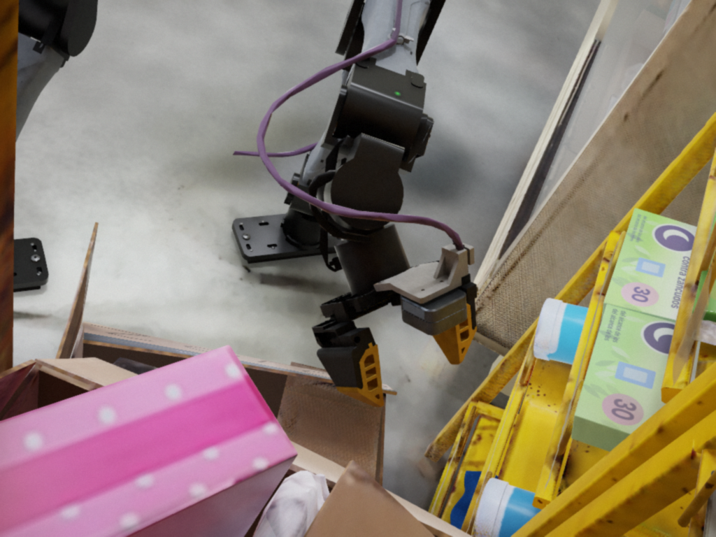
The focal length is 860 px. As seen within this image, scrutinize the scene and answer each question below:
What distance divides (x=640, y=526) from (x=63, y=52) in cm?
77.8

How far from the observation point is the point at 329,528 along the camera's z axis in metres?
0.367

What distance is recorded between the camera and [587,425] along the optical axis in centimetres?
55.1

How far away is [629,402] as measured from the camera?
562 mm

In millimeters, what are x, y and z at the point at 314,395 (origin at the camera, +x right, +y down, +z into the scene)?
(-45, 131, 888)

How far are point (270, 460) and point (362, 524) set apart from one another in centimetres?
6.2

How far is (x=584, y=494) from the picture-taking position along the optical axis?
1.610 ft

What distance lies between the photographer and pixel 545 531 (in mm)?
529

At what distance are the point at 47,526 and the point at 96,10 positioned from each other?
0.816m

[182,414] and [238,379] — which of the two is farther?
[238,379]

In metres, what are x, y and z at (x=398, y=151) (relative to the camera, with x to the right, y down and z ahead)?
(0.031, -0.090, 0.658)

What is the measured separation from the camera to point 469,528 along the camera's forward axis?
2.274 feet

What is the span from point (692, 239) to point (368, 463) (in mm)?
378

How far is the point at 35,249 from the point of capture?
1111mm

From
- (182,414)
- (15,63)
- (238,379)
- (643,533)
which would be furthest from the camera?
(643,533)

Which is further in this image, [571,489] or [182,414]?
[571,489]

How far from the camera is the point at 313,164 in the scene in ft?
3.599

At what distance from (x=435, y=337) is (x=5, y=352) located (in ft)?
1.572

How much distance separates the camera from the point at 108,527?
0.296m

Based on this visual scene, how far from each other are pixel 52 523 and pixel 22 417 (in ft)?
0.138

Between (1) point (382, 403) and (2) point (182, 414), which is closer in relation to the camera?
(2) point (182, 414)

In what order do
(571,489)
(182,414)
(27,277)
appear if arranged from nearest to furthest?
1. (182,414)
2. (571,489)
3. (27,277)

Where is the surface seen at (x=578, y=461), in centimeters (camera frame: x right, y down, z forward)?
(15.4, 13.5, 60.0)
